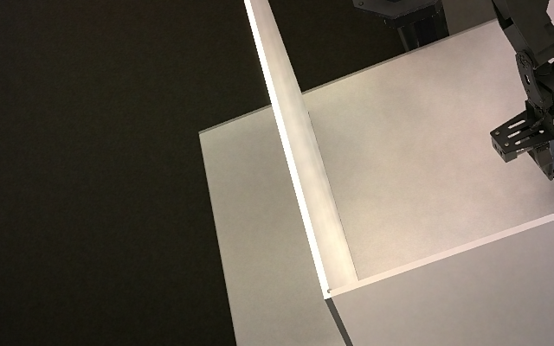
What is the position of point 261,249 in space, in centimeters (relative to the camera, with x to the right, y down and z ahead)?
(-2.4, 11.9, 138.1)

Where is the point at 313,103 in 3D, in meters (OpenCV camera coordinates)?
(0.062, -0.118, 1.502)

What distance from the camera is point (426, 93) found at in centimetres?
144.2

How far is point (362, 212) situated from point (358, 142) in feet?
0.430

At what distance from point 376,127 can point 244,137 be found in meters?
0.228

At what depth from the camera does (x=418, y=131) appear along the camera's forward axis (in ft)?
4.620

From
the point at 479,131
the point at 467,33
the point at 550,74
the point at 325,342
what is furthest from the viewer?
the point at 467,33

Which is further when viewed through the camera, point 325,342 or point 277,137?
point 277,137

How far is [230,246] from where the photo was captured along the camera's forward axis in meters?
1.400

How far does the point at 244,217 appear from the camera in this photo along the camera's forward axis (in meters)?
1.422

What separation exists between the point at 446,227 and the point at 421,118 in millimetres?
204

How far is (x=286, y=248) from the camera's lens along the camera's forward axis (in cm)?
136.8

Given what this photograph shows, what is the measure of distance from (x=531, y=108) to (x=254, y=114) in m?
0.540

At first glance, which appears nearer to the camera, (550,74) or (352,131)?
(550,74)

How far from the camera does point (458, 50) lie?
146.9cm

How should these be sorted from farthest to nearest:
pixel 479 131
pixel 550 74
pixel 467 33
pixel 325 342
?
pixel 467 33 → pixel 479 131 → pixel 325 342 → pixel 550 74

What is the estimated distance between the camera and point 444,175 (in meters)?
1.352

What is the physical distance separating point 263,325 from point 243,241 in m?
0.150

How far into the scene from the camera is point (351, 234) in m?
1.347

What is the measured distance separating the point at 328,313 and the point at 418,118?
1.162 ft

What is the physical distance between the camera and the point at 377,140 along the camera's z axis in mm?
1423

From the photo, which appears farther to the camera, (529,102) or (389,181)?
(389,181)

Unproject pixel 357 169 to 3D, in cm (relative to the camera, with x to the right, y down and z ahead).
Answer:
(12.8, -0.5, 140.5)
